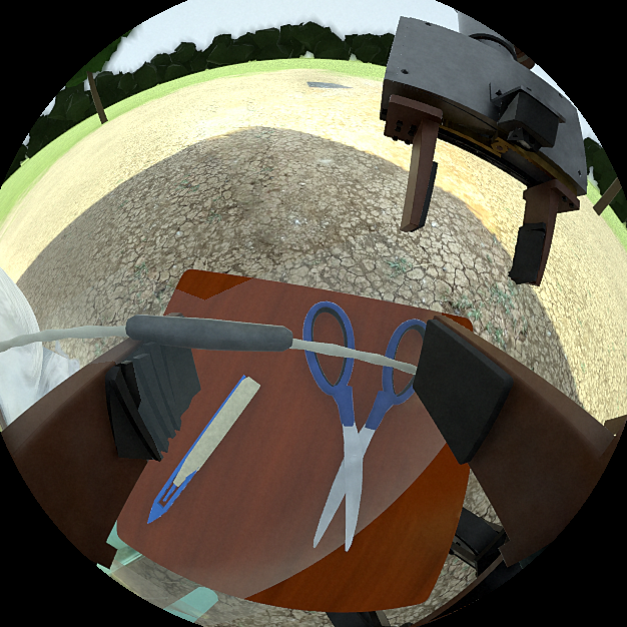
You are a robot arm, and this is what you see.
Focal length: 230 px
Depth comparison between the surface at [466, 472] and the reddish-orange stool at [387, 554]: which is farther? surface at [466, 472]
Depth comparison between the surface at [379, 357] and the surface at [364, 532]: which is farther? surface at [364, 532]
Depth comparison between the surface at [121, 396] and the surface at [450, 91]: which is farther? surface at [450, 91]
Let me know the depth of the surface at [510, 390]. Give it in meters. Round it. 0.03
What's the camera depth reading for the surface at [108, 423]? Give it in meters. Round it. 0.03
